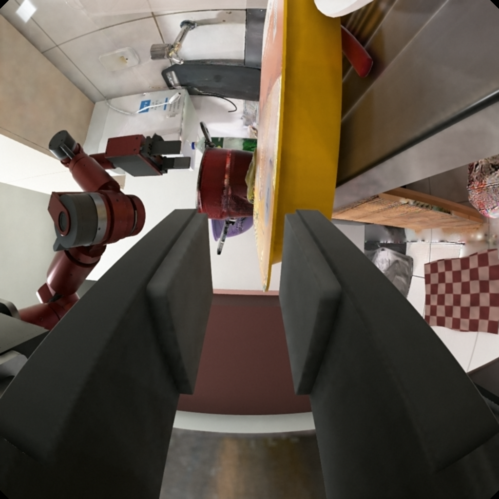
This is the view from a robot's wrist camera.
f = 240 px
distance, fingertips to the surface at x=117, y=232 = 33.1 cm
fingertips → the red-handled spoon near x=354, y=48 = 11.8 cm
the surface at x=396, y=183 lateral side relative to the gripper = right
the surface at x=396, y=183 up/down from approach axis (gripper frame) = 1.8 cm up
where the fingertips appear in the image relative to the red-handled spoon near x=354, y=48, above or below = below
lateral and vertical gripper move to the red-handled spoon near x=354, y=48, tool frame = 5.4 cm right, 8.8 cm up
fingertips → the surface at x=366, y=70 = 10.3 cm
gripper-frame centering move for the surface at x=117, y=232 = 20.2 cm left, 8.4 cm down
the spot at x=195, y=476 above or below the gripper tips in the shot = below
